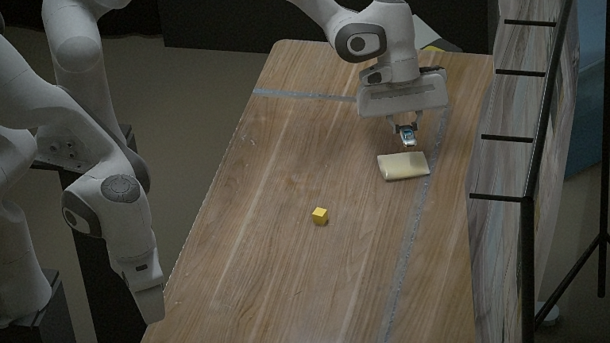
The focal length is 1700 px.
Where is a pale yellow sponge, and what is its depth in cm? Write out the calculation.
Position in the image: (400, 162)
Opposite edges: (379, 168), (427, 162)
Apparent span = sqrt((427 - 379)**2 + (168 - 162)**2) = 48 px
Real span ~ 10.6 cm
Depth = focal length * real span / apparent span = 1700 * 10.6 / 48 = 375.4 cm
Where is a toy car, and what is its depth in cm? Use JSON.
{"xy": [409, 132], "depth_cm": 370.6}
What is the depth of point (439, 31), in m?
5.42
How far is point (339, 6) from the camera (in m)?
3.73
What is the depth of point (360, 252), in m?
3.54
